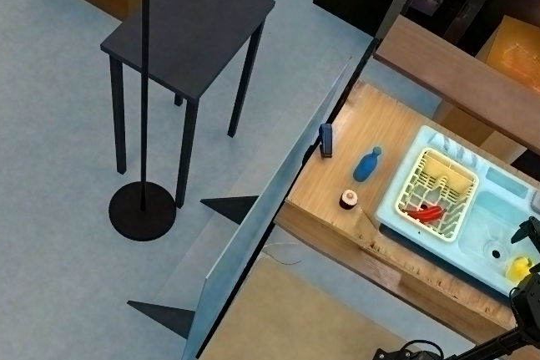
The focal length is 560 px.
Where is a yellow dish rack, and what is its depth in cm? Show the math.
Position in the image: (461, 183)
Edges: (406, 178), (466, 210)
Apparent span = √((466 − 406)² + (210 − 178)²) = 68 px
Real span ≈ 13.4 cm
Distance from the camera = focal length × real span / apparent span = 560 × 13.4 / 68 = 110.4 cm
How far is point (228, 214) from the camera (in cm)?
191.7
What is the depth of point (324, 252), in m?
1.124
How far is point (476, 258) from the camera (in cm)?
114.6
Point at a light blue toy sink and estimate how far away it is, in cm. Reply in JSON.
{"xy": [500, 194], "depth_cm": 115.5}
